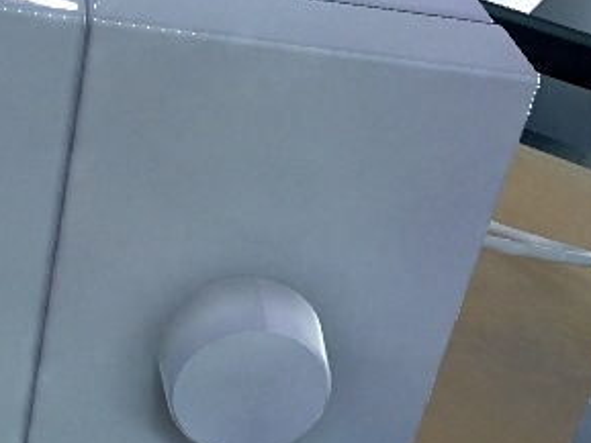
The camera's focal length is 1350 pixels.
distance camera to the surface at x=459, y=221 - 29.2 cm
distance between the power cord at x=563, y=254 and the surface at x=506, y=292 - 7.4 cm
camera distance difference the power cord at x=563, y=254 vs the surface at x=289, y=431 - 38.3 cm
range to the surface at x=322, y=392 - 28.8 cm
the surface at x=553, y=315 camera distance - 73.4 cm
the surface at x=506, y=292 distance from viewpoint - 74.4 cm
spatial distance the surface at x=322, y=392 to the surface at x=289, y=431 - 1.2 cm
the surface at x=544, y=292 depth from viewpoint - 75.3 cm
